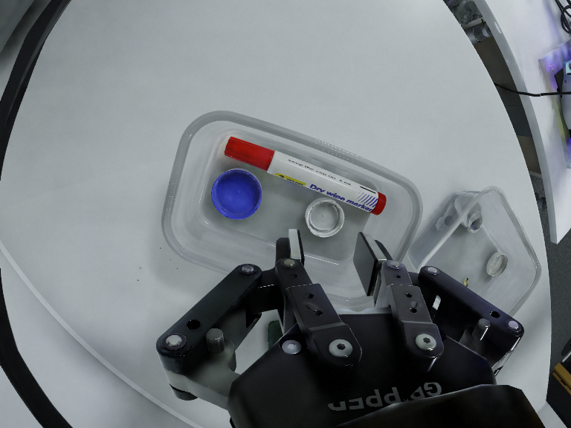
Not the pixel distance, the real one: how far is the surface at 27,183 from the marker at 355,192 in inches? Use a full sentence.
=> The actual distance between the surface at 27,183 and the marker at 355,192 is close to 13 inches.
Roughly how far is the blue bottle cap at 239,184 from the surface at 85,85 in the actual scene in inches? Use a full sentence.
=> A straight line from the blue bottle cap at 239,184 to the surface at 85,85 would be 7 inches long.
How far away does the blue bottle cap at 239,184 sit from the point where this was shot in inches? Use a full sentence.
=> Relative to the camera, the blue bottle cap at 239,184 sits at a depth of 9 inches.
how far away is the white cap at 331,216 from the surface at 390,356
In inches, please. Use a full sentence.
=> The surface at 390,356 and the white cap at 331,216 sit about 7 inches from each other.
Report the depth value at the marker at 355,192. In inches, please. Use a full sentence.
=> By my estimate, the marker at 355,192 is 8 inches from the camera.
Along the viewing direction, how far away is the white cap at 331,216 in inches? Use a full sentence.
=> The white cap at 331,216 appears at a camera distance of 9 inches.
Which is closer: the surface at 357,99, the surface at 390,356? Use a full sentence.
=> Between the surface at 357,99 and the surface at 390,356, the lens is nearest to the surface at 390,356.
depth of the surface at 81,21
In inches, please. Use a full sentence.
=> The distance from the camera to the surface at 81,21 is 7 inches.
